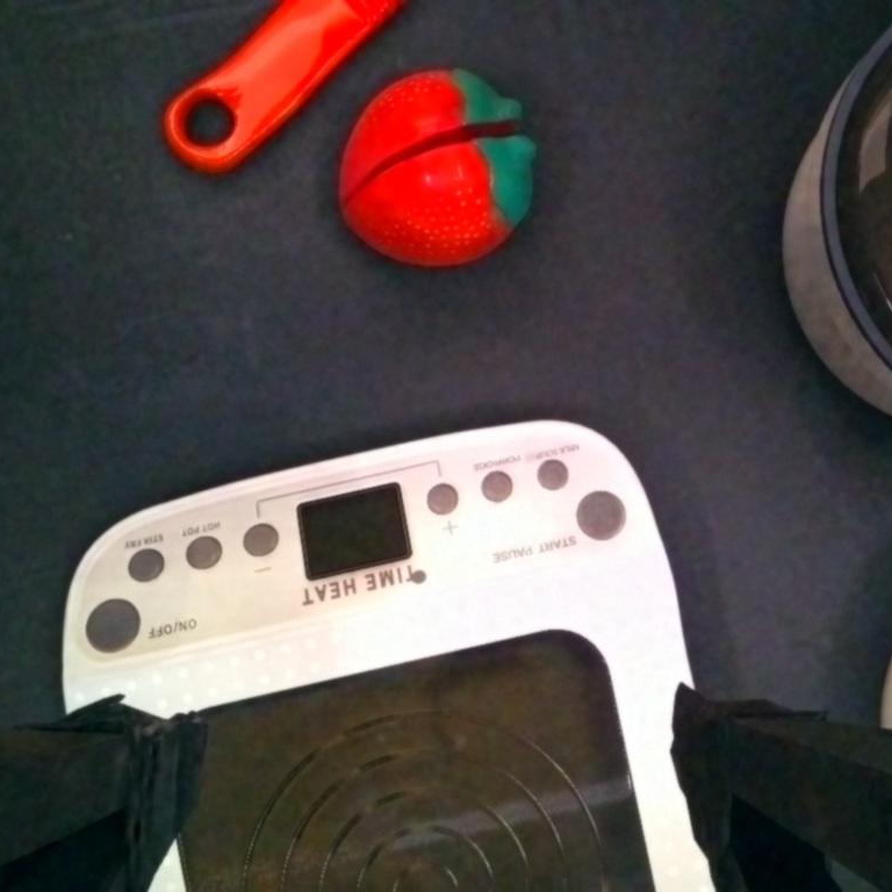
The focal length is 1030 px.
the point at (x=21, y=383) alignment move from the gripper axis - 0.128 m to the left, then 0.026 m up
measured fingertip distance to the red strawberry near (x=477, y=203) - 0.144 m
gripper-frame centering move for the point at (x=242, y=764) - 0.056 m to the left, then 0.059 m down
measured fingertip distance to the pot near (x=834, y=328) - 0.162 m
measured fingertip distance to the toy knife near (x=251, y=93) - 0.205 m
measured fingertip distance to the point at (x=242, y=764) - 0.121 m
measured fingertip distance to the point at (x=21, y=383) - 0.196 m
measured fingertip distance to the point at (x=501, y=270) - 0.170 m
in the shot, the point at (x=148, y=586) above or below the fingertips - above
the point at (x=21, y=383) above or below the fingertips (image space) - above
